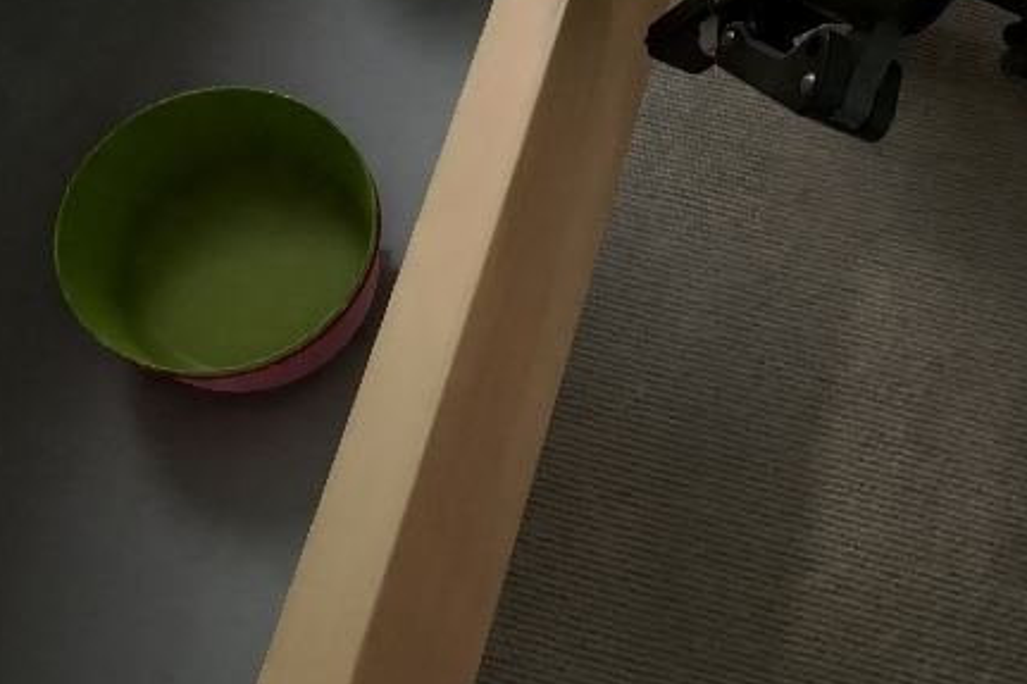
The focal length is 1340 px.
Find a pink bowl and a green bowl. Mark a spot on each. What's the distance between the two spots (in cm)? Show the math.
Pink bowl: pixel (360, 306), depth ≈ 51.9 cm
Green bowl: pixel (225, 280), depth ≈ 54.3 cm
Offset in the image plane ≈ 6.2 cm
Depth offset = 54.3 - 51.9 = 2.4 cm
Total distance = sqrt(offset in the image plane^2 + depth offset^2) = sqrt(6.2^2 + 2.4^2) = 6.6 cm
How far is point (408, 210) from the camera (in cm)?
56.7
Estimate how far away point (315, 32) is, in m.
0.596
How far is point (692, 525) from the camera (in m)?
1.065
